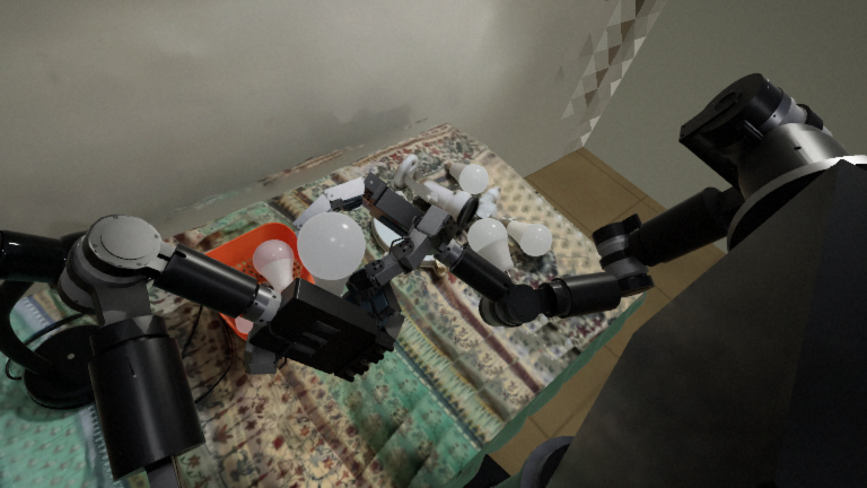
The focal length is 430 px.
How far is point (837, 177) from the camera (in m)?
0.29
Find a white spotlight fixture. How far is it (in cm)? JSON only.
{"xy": [453, 205], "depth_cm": 112.7}
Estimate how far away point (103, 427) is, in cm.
37.2
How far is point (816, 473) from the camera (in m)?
0.15
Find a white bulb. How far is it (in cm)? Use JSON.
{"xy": [472, 182], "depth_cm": 122.6}
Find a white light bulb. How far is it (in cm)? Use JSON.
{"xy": [341, 244], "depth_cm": 51.4}
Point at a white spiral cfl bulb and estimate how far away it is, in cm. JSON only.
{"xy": [491, 200], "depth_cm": 121.4}
